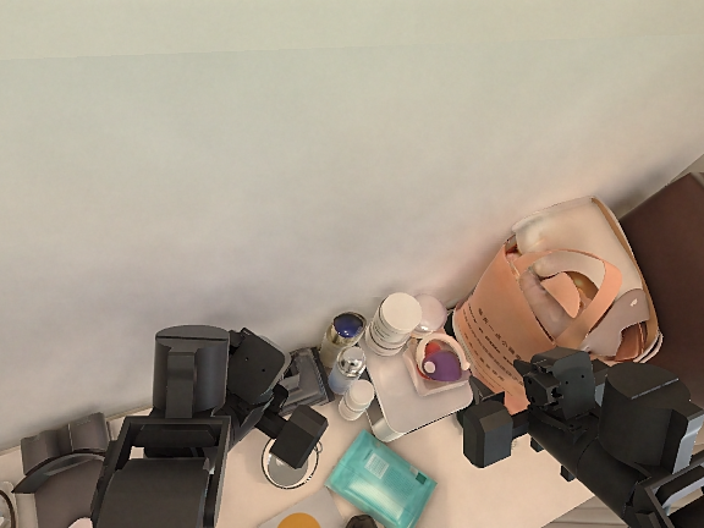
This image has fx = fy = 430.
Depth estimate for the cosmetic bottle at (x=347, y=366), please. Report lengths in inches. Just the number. 25.2
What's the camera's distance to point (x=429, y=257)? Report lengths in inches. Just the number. 23.6
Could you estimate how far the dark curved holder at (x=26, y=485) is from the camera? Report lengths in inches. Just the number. 23.0
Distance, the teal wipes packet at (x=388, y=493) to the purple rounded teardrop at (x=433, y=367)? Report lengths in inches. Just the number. 8.5
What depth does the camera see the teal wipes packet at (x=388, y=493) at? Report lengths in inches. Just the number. 26.4
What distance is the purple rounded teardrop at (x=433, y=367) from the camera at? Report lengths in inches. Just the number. 25.4
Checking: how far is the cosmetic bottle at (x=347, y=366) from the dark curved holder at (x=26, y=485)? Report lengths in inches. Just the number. 17.3
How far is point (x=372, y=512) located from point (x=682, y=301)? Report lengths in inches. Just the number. 21.3
